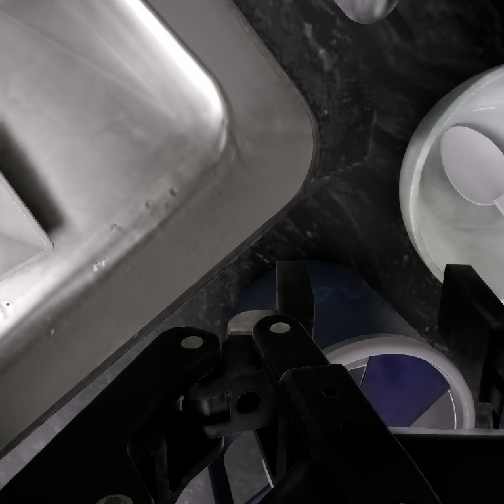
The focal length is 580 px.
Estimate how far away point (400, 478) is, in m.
0.079
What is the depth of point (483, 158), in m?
0.303
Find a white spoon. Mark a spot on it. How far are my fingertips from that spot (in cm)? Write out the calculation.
Where the fingertips would meet: at (368, 291), depth ~ 17.2 cm
White spoon: at (483, 186), depth ~ 30.2 cm
Ahead = object depth - fingertip depth = 30.2 - 17.2 = 13.0 cm
Right of the fingertips ~ 8.6 cm
Down from the fingertips ~ -4.6 cm
Total distance = sqrt(ahead**2 + right**2 + down**2) = sqrt(13.0**2 + 8.6**2 + (-4.6)**2) = 16.3 cm
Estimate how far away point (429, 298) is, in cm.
33.9
